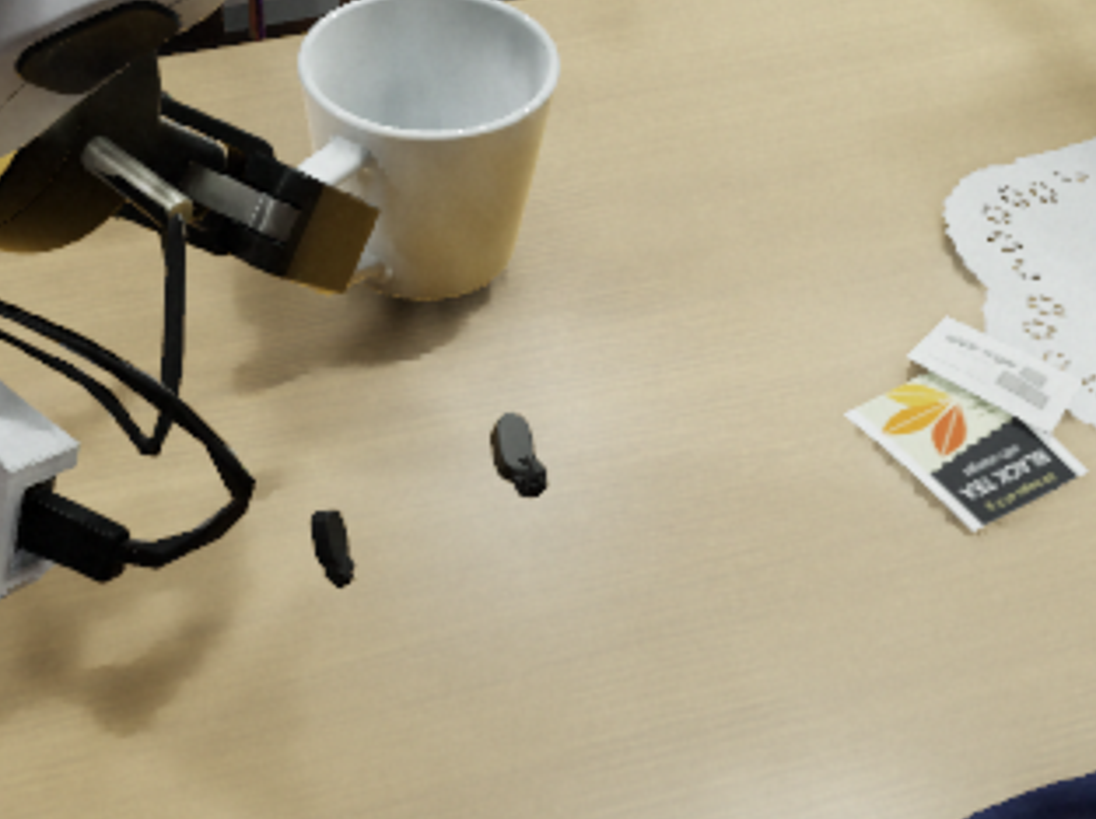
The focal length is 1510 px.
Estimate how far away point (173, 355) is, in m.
0.317
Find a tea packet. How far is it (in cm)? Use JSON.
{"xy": [978, 449], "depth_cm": 53.3}
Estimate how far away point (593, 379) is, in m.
0.564
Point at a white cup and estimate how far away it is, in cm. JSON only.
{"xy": [376, 64], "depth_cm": 59.6}
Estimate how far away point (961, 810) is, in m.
0.443
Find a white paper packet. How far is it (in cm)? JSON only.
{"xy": [989, 362], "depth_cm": 55.9}
